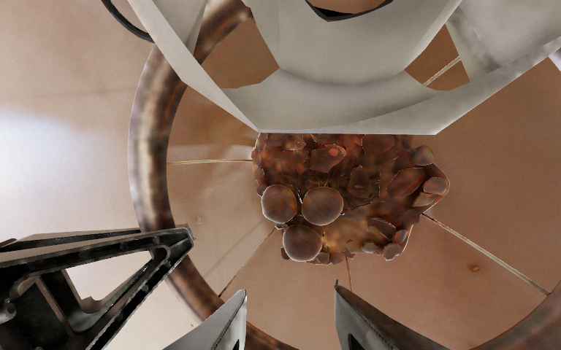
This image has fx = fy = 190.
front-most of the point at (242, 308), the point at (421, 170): The point at (242, 308).
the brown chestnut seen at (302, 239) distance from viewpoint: 13 centimeters.
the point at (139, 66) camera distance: 19 centimeters.
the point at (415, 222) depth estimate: 12 centimeters.
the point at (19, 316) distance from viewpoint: 8 centimeters.
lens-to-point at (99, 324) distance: 9 centimeters.
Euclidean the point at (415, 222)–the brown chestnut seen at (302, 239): 7 centimeters.
